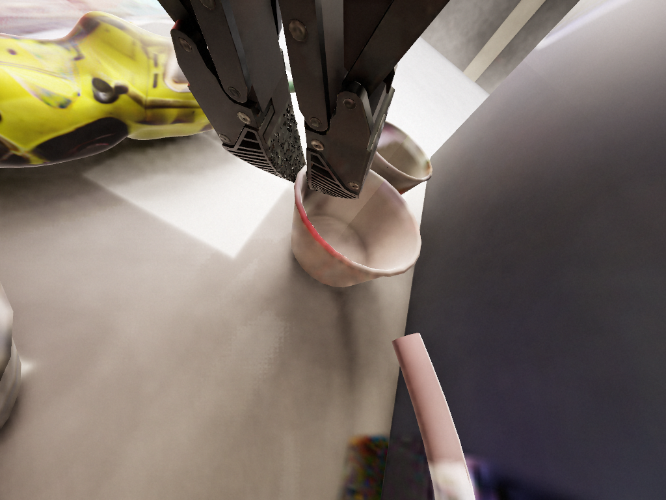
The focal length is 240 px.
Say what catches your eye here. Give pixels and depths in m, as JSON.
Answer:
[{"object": "curved cable", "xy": [406, 349], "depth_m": 0.082}]

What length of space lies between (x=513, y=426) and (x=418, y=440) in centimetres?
4.8

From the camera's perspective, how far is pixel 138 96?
0.127 metres

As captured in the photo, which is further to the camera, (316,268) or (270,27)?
(316,268)

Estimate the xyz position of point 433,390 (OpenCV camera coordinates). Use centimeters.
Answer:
(3.1, 4.4, 7.5)

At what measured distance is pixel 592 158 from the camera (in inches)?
4.74

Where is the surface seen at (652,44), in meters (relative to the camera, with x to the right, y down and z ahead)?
(0.168, -0.108, 0.127)

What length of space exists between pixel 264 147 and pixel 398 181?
0.145m

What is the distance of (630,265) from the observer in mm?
84

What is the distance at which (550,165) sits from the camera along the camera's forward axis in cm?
14.2

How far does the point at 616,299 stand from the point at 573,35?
0.830 ft

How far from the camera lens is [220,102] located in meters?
0.084

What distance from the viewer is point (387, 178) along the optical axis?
0.214 meters

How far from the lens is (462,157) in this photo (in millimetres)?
261

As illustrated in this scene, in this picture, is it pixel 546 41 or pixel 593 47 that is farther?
pixel 546 41

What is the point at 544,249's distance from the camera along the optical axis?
0.116 meters

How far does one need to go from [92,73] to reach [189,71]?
89 millimetres

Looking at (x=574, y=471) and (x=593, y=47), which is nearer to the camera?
(x=574, y=471)
